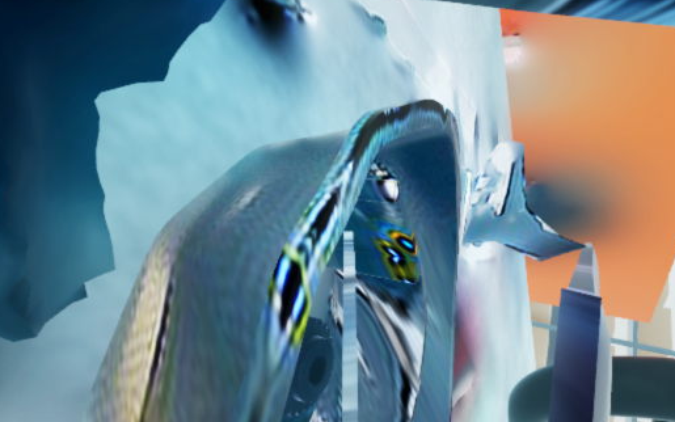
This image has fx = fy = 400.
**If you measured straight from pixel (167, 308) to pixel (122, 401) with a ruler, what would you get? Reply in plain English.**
distance from pixel (167, 308) to pixel (122, 401) is roughly 23 millimetres

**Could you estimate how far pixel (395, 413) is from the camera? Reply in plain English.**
The range from the camera to pixel (395, 413) is 175 millimetres.

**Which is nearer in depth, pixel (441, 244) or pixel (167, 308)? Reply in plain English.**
Of pixel (441, 244) and pixel (167, 308), the shallower in depth is pixel (167, 308).

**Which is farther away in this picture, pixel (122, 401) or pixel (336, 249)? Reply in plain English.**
Comparing pixel (336, 249) and pixel (122, 401), the more distant object is pixel (336, 249).

